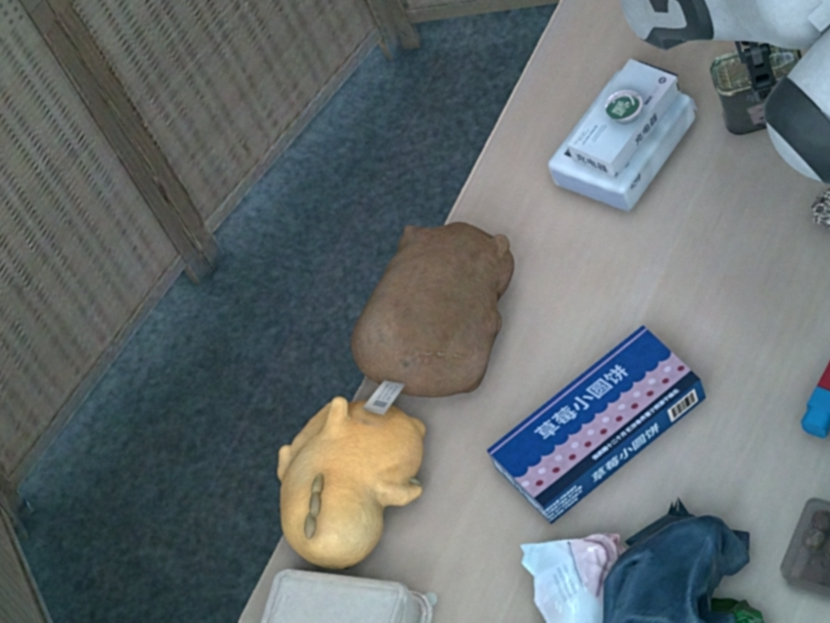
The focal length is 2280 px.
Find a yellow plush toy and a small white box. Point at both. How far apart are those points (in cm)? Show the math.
Yellow plush toy: pixel (352, 460), depth ≈ 236.9 cm
Small white box: pixel (609, 151), depth ≈ 249.9 cm
Gap in the image plane ≈ 43.0 cm
Depth gap = 249.9 - 236.9 = 13.0 cm
Straight-line distance = sqrt(gap in the image plane^2 + depth gap^2) = sqrt(43.0^2 + 13.0^2) = 44.9 cm
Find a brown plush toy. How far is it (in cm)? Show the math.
Location: (458, 323)
Opposite edges: (405, 394), (461, 222)
Size in pixels = sqrt((461 - 405)^2 + (394 - 222)^2) = 181 px
Actual size ≈ 20.4 cm
Distance from the camera = focal length * actual size / size in pixels = 2280 * 20.4 / 181 = 257.0 cm
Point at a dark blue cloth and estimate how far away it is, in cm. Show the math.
Location: (676, 562)
Opposite edges: (616, 559), (749, 559)
Size in pixels = 749 - 616 = 133 px
Actual size ≈ 13.2 cm
Distance from the camera = focal length * actual size / size in pixels = 2280 * 13.2 / 133 = 226.3 cm
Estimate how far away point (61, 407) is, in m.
3.407
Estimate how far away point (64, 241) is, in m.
3.276
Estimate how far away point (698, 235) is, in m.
2.501
